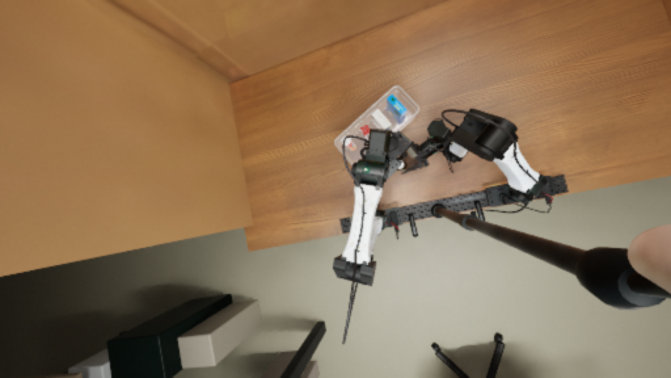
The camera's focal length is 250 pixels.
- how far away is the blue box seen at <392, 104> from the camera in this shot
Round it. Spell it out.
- ninety-one centimetres
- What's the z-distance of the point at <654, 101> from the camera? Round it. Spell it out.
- eighty-one centimetres
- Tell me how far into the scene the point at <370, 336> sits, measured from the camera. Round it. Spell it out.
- one hundred seventy-five centimetres
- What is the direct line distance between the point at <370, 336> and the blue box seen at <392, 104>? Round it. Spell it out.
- one hundred fifty-six centimetres
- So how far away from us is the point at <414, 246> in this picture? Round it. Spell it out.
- one hundred sixty-nine centimetres
